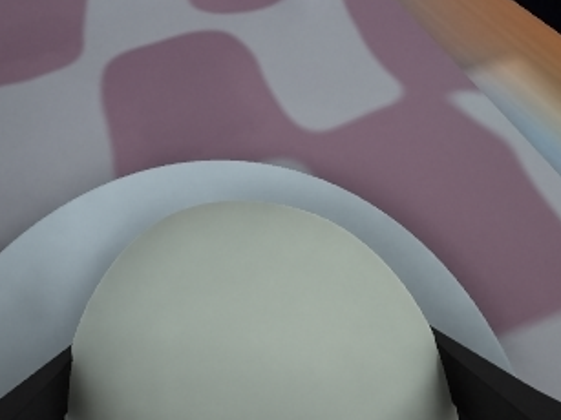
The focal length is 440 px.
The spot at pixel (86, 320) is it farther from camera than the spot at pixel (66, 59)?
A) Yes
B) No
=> B) No
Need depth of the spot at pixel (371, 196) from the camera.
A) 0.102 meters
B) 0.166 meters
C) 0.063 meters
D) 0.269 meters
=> B) 0.166 meters
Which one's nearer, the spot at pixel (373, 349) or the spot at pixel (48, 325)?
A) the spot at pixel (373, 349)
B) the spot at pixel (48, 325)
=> A) the spot at pixel (373, 349)
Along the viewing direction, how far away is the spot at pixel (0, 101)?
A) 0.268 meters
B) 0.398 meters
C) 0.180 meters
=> C) 0.180 meters
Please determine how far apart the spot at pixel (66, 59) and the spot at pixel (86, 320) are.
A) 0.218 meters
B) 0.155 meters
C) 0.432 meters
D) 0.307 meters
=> B) 0.155 meters
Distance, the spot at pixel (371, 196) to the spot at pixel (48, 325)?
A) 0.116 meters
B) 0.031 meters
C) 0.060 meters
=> A) 0.116 meters
